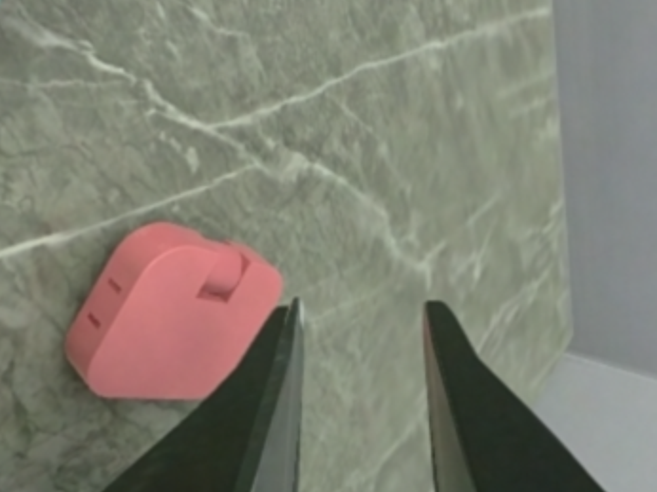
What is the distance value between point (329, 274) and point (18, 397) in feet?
0.496

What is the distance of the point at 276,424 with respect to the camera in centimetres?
11.2

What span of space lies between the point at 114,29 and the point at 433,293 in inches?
10.19

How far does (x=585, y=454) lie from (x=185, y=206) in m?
0.505

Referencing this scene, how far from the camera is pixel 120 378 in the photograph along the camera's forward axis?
9.14 inches

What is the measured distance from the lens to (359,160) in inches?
13.31

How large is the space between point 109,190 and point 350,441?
21.2 cm

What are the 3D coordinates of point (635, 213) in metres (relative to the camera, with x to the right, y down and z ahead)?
(0.257, -0.027, 0.578)

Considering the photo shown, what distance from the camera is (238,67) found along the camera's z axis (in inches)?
10.46

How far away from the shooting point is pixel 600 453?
0.625 m

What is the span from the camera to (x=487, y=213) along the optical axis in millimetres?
460

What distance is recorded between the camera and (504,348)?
0.532 m

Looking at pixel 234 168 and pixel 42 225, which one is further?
pixel 234 168

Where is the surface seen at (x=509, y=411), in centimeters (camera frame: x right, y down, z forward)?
(2.8, 2.5, 10.7)

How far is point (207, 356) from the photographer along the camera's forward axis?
0.839 feet
